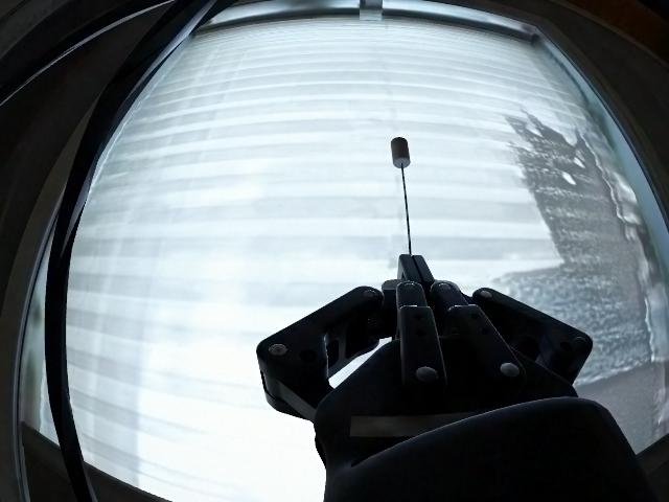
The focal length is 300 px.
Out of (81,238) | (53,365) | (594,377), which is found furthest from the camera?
(81,238)

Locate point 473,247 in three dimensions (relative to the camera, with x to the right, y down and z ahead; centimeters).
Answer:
(10.8, -0.3, 21.2)

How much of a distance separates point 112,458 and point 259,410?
0.147 metres

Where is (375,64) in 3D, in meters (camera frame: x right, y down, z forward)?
(0.053, -0.240, 0.324)

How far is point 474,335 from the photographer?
84 millimetres

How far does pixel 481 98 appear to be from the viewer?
0.947ft

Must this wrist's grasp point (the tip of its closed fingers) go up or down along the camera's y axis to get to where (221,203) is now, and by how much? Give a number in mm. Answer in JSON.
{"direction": "up", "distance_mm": 52}

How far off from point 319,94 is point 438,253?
21.2 centimetres

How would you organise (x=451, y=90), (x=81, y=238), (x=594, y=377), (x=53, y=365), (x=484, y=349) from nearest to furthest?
(x=53, y=365) < (x=484, y=349) < (x=594, y=377) < (x=81, y=238) < (x=451, y=90)

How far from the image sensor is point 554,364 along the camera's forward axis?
0.078m

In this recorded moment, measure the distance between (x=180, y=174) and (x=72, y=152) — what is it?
175 mm

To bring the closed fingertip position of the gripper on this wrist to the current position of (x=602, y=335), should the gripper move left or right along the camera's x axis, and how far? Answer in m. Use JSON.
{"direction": "right", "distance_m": 0.188}

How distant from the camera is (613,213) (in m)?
0.221

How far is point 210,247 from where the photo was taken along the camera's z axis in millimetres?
221

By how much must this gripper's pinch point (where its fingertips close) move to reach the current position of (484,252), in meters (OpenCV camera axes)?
(0.073, -0.010, 0.040)

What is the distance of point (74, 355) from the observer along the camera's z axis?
0.597 ft

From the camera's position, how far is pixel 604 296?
0.187m

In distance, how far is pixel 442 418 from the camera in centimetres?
6.1

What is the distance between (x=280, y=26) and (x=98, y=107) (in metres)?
0.533

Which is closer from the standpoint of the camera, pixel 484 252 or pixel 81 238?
pixel 484 252

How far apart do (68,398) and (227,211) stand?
0.670ft

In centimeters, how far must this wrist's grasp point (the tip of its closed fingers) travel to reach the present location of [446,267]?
5.3

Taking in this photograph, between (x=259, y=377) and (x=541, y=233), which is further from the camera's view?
(x=541, y=233)

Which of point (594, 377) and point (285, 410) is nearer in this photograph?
point (285, 410)

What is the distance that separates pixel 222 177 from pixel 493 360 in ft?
0.820

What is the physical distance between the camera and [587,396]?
6.09 inches

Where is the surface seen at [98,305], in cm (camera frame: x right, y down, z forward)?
(-21.0, 4.9, 20.1)
